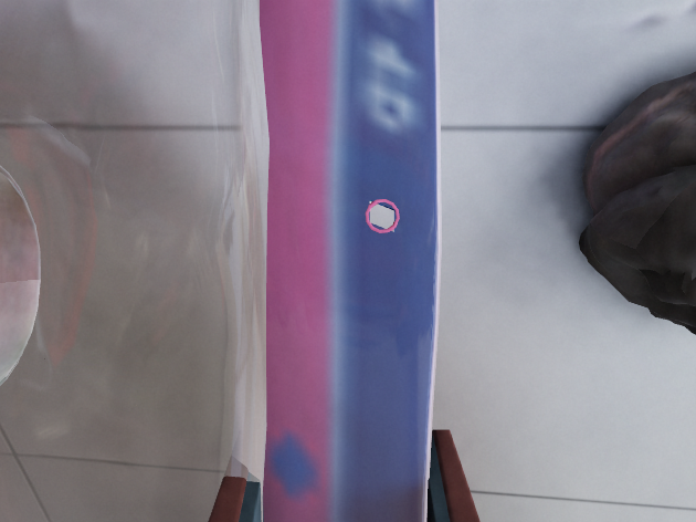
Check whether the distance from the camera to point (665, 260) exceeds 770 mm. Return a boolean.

false

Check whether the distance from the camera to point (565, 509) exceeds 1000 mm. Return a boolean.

false

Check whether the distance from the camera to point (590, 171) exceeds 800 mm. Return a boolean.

false

